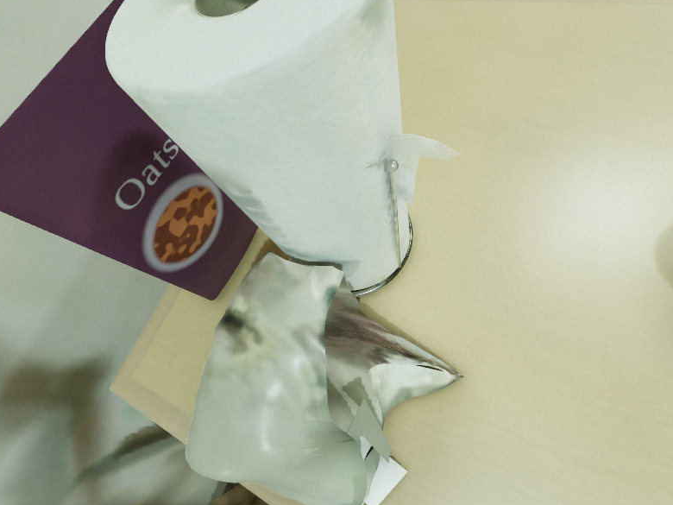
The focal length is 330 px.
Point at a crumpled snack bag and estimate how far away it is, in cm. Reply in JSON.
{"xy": [288, 336], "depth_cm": 25.0}
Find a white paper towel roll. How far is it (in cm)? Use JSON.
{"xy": [271, 141], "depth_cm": 14.6}
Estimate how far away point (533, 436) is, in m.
0.284
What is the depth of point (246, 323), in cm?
25.8
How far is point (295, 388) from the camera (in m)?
0.245
